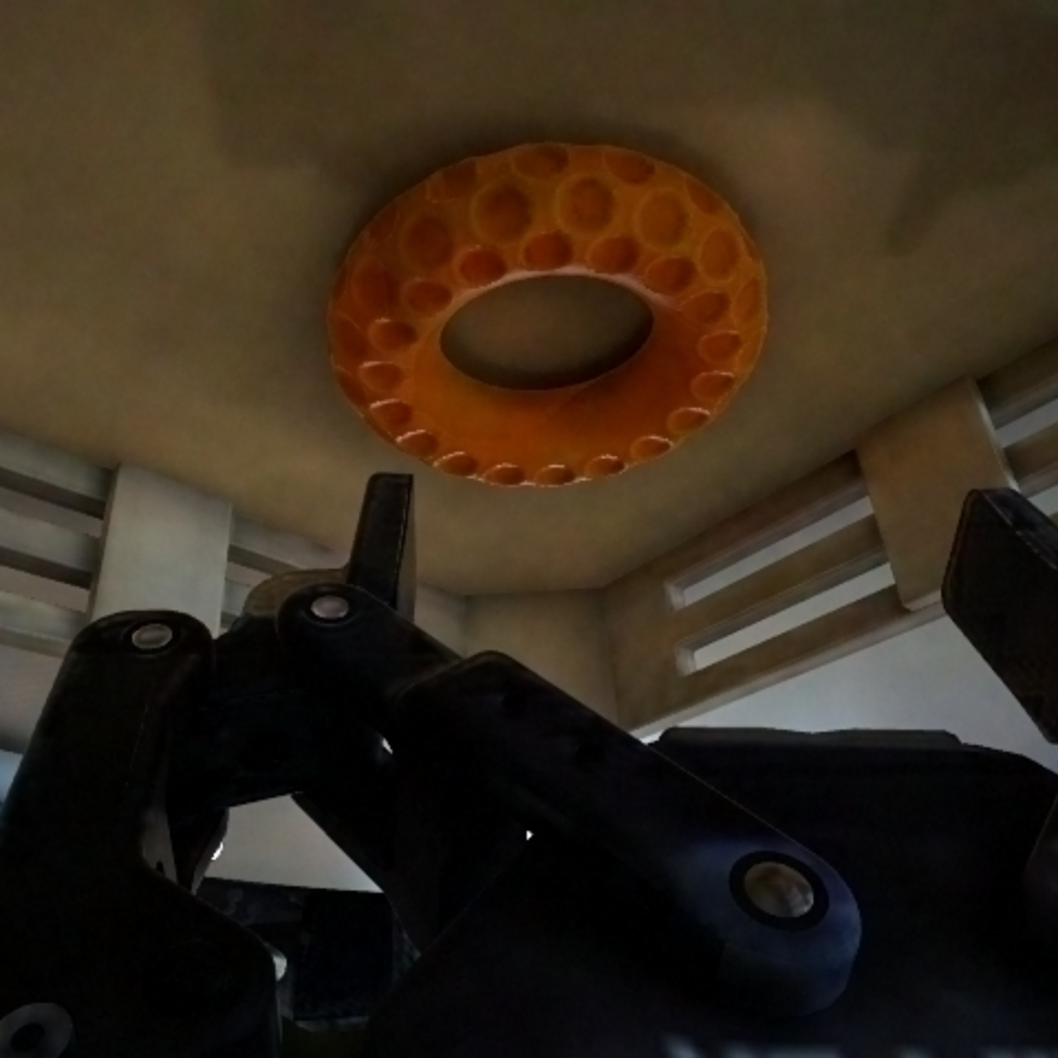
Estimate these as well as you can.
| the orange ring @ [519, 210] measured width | 84 millimetres |
